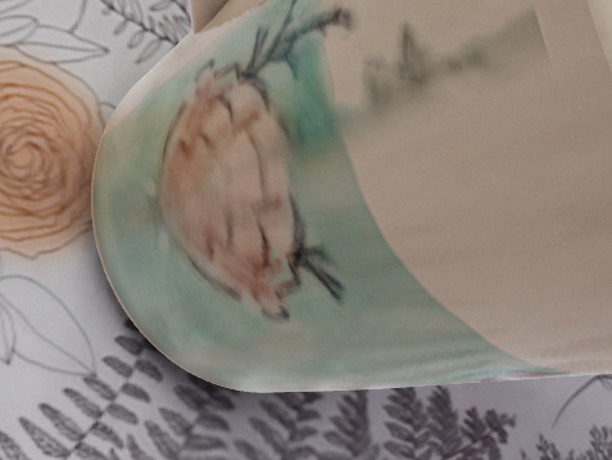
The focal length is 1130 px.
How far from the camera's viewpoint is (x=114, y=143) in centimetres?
21.6

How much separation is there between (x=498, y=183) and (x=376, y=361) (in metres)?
0.06

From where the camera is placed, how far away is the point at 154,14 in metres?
0.24

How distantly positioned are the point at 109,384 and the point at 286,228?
7.3 cm

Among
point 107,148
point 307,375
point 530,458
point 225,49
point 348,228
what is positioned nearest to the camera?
point 348,228

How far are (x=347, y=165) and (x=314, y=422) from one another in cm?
11.0

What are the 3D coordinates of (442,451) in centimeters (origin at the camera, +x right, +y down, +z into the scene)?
(3.2, 5.2, 26.5)

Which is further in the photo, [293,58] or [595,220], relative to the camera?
[293,58]

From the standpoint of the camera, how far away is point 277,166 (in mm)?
162

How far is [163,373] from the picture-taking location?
22.8cm

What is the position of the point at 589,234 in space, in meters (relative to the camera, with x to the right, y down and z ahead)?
(0.031, 0.000, 0.123)

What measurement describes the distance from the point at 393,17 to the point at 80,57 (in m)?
0.11

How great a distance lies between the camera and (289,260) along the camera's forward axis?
0.17 metres

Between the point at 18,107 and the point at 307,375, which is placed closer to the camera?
the point at 307,375

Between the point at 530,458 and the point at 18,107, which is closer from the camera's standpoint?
the point at 18,107

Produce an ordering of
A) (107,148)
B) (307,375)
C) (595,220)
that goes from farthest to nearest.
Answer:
1. (107,148)
2. (307,375)
3. (595,220)

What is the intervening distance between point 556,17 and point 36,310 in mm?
133

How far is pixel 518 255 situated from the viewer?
133mm

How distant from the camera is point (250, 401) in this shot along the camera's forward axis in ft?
0.78

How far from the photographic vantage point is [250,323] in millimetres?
189

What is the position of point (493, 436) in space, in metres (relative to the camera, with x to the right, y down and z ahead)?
(0.046, 0.050, 0.275)

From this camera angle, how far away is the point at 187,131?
184 mm
